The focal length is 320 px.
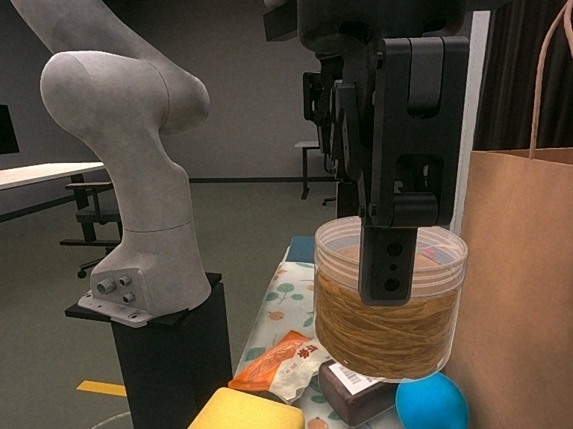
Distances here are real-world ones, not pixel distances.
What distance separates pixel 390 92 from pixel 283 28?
26.6 centimetres

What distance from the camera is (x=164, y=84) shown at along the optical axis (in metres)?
0.45

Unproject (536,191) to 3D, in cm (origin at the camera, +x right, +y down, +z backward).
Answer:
(17.3, -1.6, -21.9)

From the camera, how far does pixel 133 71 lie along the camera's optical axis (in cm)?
40.6

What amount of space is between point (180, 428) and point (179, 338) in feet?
0.63

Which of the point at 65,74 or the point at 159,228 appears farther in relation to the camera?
the point at 159,228

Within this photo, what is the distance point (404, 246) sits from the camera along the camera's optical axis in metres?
0.13

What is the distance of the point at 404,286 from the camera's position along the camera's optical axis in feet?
0.43

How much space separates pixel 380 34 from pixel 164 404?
0.64 m

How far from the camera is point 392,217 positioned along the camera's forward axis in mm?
104

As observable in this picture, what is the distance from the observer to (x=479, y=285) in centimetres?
28.3

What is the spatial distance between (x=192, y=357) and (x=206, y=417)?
231 millimetres

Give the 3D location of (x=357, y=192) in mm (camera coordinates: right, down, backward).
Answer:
(48, -15, -216)

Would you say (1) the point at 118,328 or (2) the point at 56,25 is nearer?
(2) the point at 56,25

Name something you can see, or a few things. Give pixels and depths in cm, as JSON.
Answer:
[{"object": "round clear tub", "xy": [351, 344], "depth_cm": 16.5}]

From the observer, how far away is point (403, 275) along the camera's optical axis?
12.9 centimetres

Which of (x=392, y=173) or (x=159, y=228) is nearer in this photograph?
(x=392, y=173)

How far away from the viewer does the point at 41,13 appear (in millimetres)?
436
